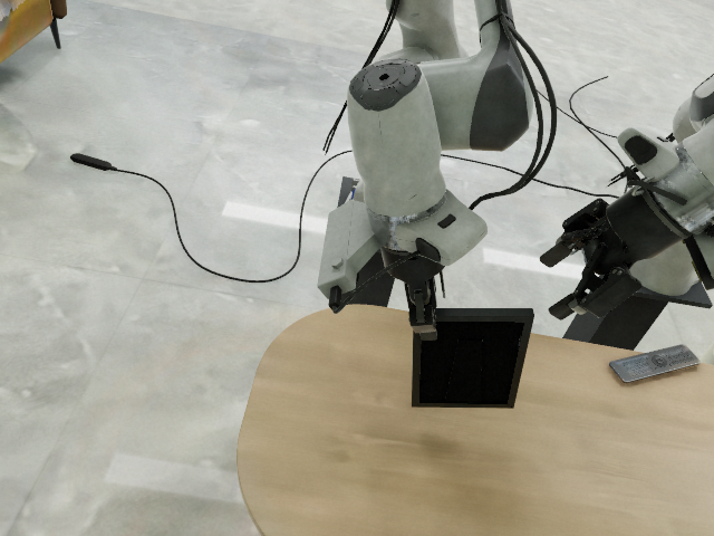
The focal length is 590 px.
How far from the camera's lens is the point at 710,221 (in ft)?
1.94

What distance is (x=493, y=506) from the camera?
83.2 centimetres

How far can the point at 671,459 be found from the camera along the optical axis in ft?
3.07

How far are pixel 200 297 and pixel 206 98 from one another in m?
1.13

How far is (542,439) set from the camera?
0.93 m

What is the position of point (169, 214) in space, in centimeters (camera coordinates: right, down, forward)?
(-59.2, -16.7, 186.0)

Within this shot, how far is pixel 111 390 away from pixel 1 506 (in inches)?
12.23

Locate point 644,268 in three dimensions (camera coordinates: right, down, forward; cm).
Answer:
(60.3, 0.1, 123.9)

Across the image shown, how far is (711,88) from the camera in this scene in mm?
611

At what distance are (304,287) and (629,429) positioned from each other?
0.98 m

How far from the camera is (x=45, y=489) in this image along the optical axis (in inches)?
46.68

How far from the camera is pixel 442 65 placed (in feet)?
2.02

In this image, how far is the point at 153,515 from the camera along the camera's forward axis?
46.51 inches

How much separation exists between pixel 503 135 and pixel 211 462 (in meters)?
0.99

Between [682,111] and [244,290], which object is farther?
[244,290]

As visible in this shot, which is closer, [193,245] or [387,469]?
[387,469]

